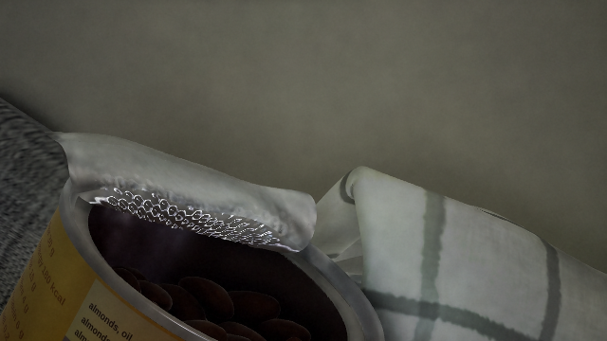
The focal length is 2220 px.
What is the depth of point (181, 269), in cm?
57.4
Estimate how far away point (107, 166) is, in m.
0.529
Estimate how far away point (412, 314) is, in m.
0.556
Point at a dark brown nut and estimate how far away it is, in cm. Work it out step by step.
Position in the image: (220, 304)
Endpoints: (190, 276), (232, 317)
Size in the image = √((232 - 190)² + (317 - 276)²) = 59 px
Physical size ≈ 1.5 cm
Distance = focal length · physical size / size in the image = 2220 · 1.5 / 59 = 56.4 cm
